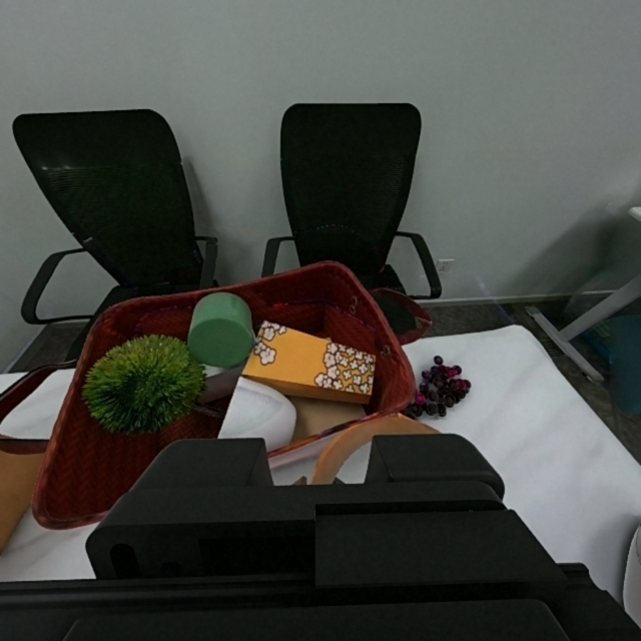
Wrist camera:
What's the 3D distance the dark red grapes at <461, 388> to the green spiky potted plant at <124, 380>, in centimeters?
About 47.2 centimeters
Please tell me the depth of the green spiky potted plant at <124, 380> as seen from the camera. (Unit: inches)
About 9.7 inches
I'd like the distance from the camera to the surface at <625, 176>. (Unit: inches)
About 37.8 inches
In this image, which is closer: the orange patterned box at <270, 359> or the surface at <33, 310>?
The orange patterned box at <270, 359>
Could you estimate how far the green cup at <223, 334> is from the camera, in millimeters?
About 294 millimeters
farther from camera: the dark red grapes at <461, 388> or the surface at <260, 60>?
The surface at <260, 60>
